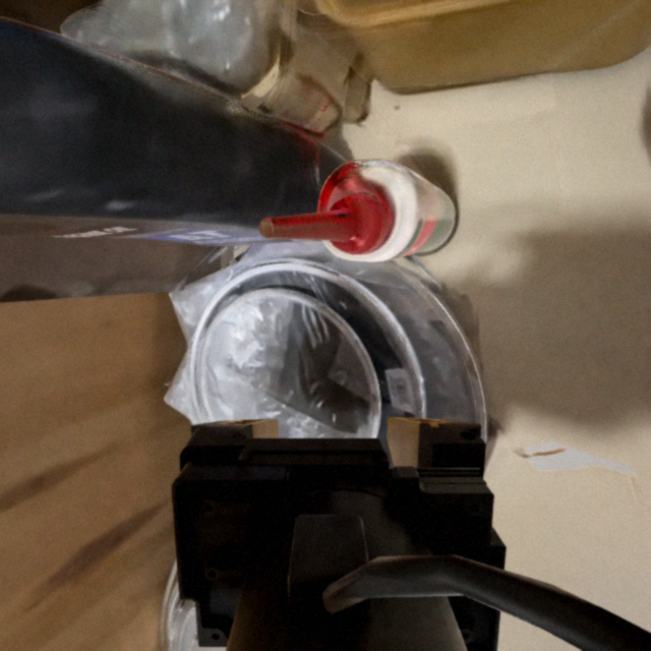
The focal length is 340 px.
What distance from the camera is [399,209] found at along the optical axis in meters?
0.125

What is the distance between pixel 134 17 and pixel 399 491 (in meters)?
0.242

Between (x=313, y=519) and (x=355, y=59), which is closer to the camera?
(x=313, y=519)

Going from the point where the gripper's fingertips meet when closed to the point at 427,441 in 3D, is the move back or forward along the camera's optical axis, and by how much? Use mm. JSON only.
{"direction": "back", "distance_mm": 70}

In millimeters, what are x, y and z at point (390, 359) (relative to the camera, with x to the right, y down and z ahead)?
(45, 24, 237)

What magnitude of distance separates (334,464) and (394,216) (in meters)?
0.089

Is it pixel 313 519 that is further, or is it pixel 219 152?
pixel 219 152

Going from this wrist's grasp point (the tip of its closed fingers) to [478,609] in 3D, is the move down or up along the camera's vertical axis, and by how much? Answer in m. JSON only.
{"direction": "down", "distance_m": 0.031}

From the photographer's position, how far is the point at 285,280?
0.865ft

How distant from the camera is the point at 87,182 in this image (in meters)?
0.115

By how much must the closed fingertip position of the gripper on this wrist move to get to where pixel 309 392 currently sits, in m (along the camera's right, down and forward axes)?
(-0.017, -0.011, 0.060)

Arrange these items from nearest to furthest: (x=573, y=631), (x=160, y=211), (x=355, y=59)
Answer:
1. (x=573, y=631)
2. (x=160, y=211)
3. (x=355, y=59)

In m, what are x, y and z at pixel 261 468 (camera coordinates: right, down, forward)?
(-0.020, 0.044, 0.106)

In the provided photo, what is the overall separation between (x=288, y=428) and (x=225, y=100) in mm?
225

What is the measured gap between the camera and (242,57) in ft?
0.508

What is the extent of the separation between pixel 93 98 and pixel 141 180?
26mm

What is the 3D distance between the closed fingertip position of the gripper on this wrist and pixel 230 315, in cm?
13.5

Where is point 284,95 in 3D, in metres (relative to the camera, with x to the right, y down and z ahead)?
(-0.020, -0.111, 0.164)

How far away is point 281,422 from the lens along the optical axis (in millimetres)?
280

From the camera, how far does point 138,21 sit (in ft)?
0.550

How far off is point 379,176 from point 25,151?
0.373 ft

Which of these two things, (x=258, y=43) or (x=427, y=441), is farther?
(x=258, y=43)

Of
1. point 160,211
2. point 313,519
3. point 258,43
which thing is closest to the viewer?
point 313,519

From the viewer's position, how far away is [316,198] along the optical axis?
19.5 centimetres

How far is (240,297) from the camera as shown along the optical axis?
269mm

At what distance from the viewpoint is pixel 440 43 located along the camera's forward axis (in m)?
0.160

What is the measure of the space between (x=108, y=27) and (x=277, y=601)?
0.254m
